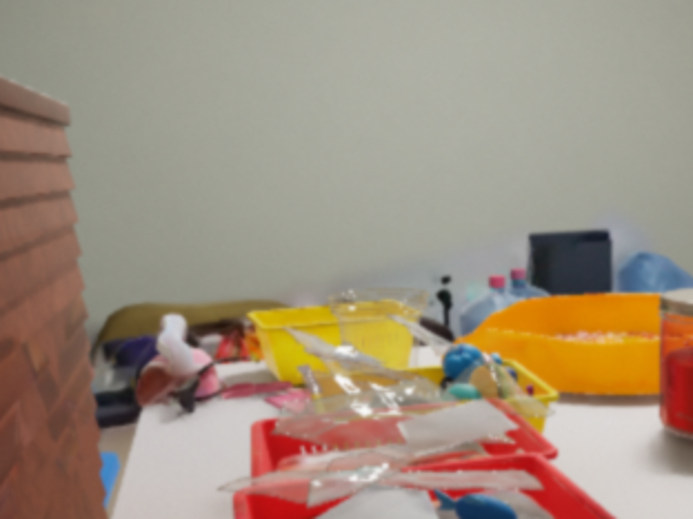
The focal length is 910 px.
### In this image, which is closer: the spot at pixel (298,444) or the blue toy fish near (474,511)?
The blue toy fish near (474,511).

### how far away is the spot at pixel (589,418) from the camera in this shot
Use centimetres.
About 70.0 centimeters.

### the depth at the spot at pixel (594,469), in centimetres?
About 58.3 centimeters.

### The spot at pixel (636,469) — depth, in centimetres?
About 57.7 centimeters.

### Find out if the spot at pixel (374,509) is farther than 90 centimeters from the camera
No.

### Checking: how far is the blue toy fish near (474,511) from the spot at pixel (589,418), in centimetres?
About 35.6 centimeters.

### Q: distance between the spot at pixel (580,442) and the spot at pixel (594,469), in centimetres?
About 5.8 centimeters.

